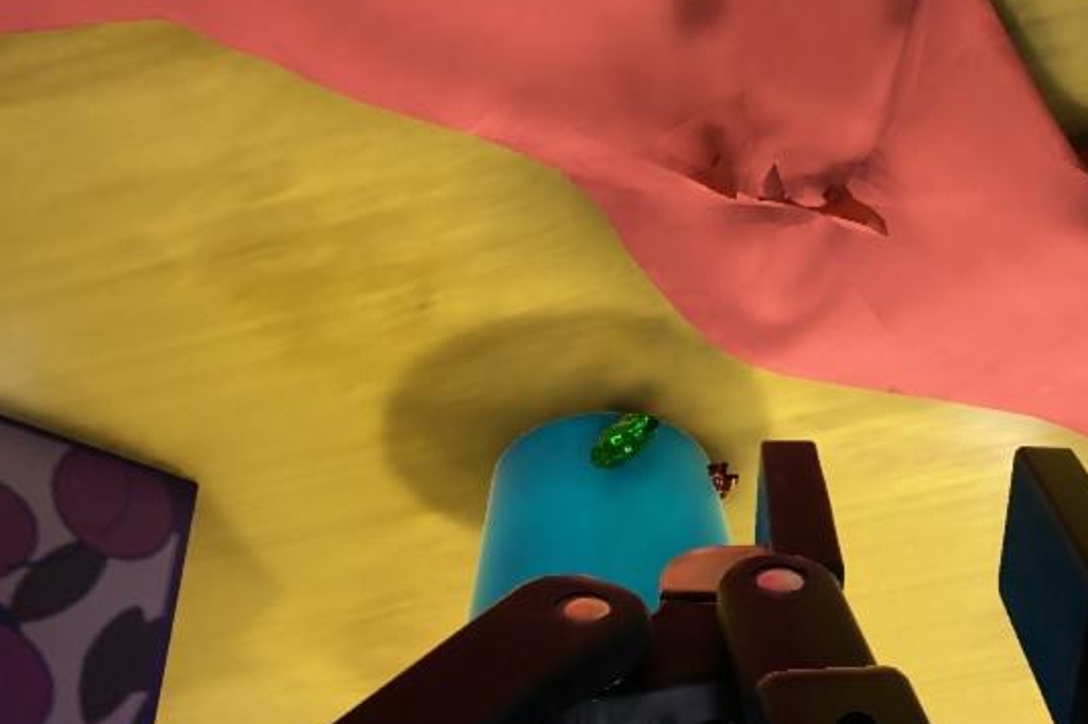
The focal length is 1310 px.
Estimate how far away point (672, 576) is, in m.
0.136
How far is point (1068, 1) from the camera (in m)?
0.252
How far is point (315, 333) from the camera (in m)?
0.312
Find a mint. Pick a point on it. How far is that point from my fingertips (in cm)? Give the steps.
Where the fingertips would meet: pixel (907, 511), depth ≈ 17.1 cm
Mint: pixel (620, 435), depth ≈ 31.9 cm
Forward = object depth - fingertip depth = 31.9 - 17.1 = 14.8 cm
Right of the fingertips ≈ -4.3 cm
Down from the fingertips ≈ -1.3 cm
Straight-line distance = √(forward² + right² + down²) = √(14.8² + (-4.3)² + (-1.3)²) = 15.5 cm
